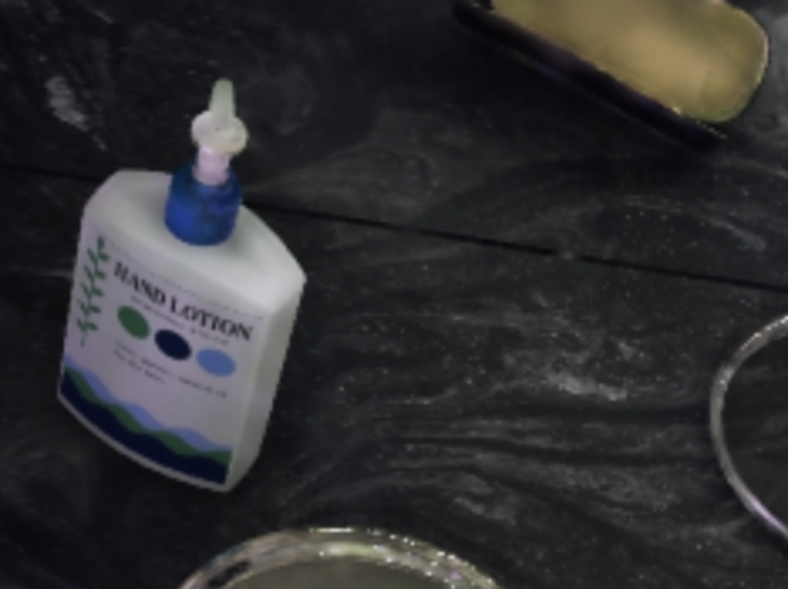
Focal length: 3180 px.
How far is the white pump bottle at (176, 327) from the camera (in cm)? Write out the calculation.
Real size ≈ 9.9 cm
Edges: (70, 300), (285, 356)
Size in the image = √((285 - 70)² + (356 - 300)²) = 222 px
Depth = focal length × real size / size in the image = 3180 × 9.9 / 222 = 141.8 cm
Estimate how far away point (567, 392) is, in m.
1.543
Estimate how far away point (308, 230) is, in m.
1.555
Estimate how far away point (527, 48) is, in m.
1.611
